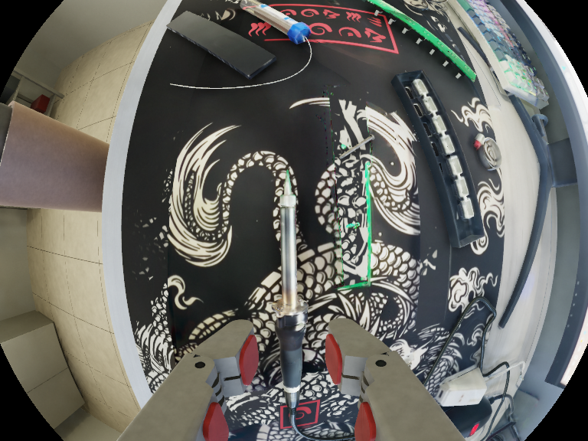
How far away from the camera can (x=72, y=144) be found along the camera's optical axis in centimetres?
21.2

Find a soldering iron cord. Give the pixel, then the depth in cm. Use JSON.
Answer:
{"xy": [491, 319], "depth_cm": 15.5}

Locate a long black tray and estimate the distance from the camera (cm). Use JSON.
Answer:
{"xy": [436, 120], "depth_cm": 15.5}

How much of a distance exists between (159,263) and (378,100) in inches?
9.38

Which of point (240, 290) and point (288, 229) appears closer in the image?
point (288, 229)

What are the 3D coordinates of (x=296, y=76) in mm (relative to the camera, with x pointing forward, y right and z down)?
(165, 2, -126)

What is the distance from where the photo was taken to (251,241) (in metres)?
0.162

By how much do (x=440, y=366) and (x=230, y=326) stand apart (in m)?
0.218

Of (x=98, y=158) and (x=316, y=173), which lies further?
(x=98, y=158)

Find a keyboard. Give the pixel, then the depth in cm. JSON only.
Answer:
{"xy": [501, 82], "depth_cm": 15.5}

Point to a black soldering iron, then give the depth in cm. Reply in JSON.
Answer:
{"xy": [289, 332], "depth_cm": 13.8}

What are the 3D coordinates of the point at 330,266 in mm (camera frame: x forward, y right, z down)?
(162, 27, 34)

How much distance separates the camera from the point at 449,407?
0.159 m

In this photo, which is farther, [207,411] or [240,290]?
[240,290]

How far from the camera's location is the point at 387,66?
16.6cm

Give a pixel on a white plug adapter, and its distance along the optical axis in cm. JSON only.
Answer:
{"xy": [468, 383], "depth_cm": 14.0}

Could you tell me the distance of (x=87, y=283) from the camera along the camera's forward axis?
91.4 cm

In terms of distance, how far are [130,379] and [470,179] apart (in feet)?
1.363

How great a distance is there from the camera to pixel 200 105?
0.164 m

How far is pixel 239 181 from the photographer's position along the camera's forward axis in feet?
0.535

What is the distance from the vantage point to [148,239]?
162 millimetres

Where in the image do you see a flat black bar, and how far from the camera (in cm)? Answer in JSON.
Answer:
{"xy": [256, 60], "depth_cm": 15.9}

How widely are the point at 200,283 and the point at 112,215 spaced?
118 millimetres
